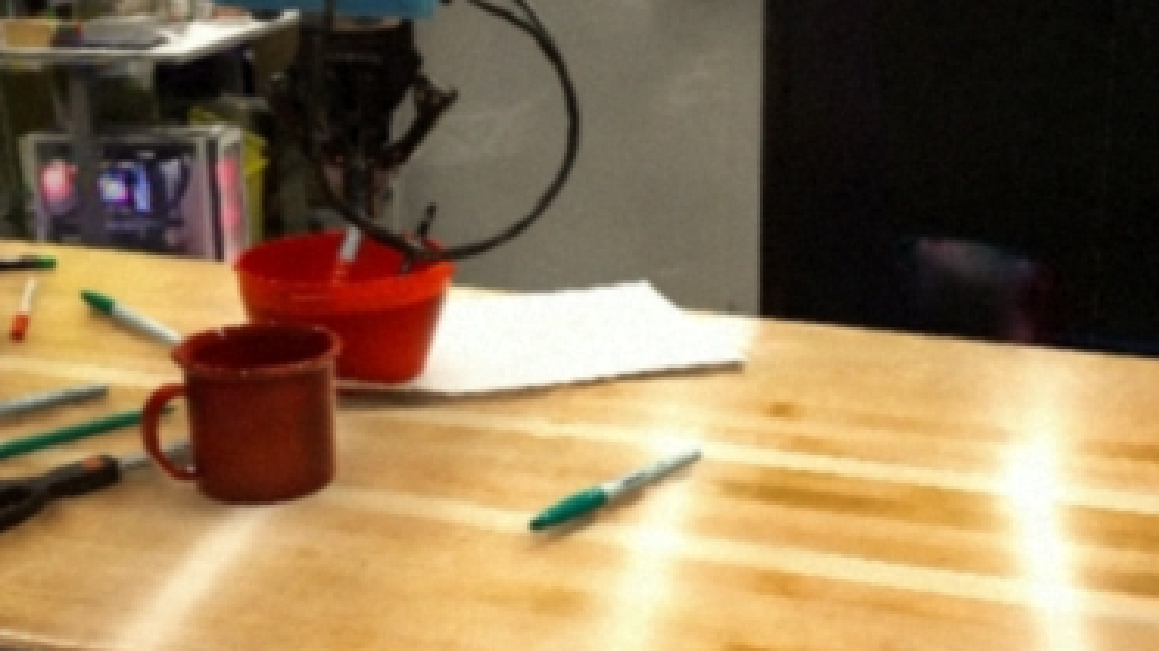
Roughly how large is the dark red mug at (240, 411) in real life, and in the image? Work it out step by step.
Real span ≈ 10.2 cm
Opposite edges: (143, 407), (335, 416)
Apparent span = √((335 - 143)² + (416 - 407)²) = 192 px
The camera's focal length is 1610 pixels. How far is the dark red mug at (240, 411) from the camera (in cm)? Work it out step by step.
Depth = focal length · real span / apparent span = 1610 · 10.2 / 192 = 85.5 cm
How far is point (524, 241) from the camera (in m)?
2.59
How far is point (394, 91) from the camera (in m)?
1.05
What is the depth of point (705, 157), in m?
2.21
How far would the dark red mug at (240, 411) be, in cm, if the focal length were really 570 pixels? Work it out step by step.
Depth = focal length · real span / apparent span = 570 · 10.2 / 192 = 30.3 cm
